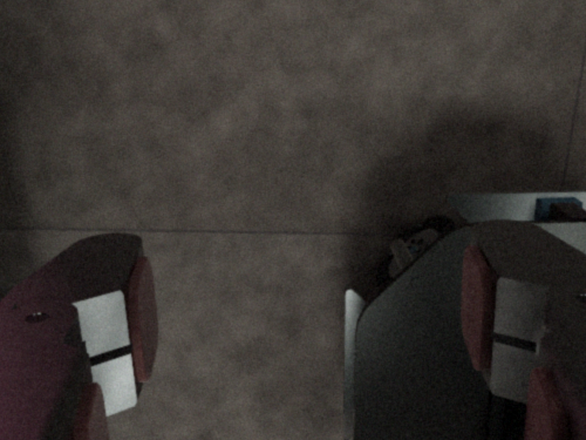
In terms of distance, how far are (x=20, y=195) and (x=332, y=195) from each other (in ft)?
1.577

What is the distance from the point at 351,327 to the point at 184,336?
312 mm

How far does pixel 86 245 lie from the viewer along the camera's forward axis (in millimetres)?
193

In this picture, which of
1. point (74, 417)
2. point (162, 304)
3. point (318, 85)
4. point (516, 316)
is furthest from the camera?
point (162, 304)

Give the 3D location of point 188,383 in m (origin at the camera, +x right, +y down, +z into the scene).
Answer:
(-0.180, 0.280, 1.130)

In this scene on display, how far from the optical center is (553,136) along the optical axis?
1009 millimetres

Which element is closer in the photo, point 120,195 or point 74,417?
point 74,417

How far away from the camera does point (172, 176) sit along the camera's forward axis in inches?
39.80

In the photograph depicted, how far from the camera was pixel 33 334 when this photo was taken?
0.451 feet

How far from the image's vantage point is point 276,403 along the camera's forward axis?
3.768 feet

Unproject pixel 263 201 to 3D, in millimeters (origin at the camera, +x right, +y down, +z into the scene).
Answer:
(-47, -29, 1028)

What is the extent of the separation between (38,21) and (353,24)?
0.447 metres

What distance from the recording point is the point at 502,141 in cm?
100.9

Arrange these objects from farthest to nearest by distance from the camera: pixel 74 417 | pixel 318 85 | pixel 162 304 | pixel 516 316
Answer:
pixel 162 304, pixel 318 85, pixel 516 316, pixel 74 417

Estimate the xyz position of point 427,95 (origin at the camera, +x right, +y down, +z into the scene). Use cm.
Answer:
(20.0, -18.5, 98.3)

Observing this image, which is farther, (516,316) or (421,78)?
(421,78)

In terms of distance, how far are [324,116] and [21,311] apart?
865mm

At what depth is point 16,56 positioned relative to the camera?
0.946 m

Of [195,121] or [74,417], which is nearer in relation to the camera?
[74,417]

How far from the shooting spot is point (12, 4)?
923 mm

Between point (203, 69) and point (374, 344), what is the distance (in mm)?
463

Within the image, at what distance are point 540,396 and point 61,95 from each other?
0.955 meters

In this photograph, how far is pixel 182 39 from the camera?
0.946m
